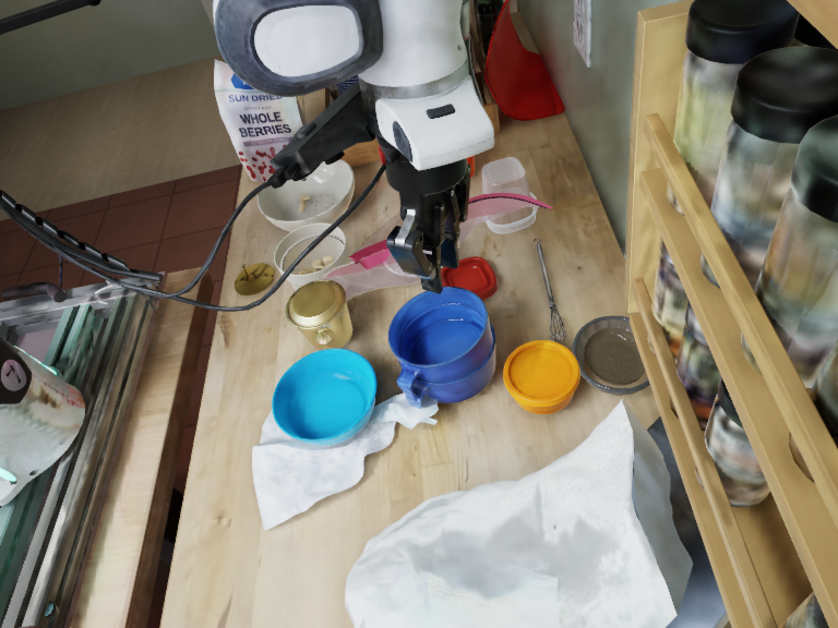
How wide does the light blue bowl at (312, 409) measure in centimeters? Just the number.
11.1
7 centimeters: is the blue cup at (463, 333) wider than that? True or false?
True
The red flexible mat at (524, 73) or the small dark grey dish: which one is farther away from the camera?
red flexible mat
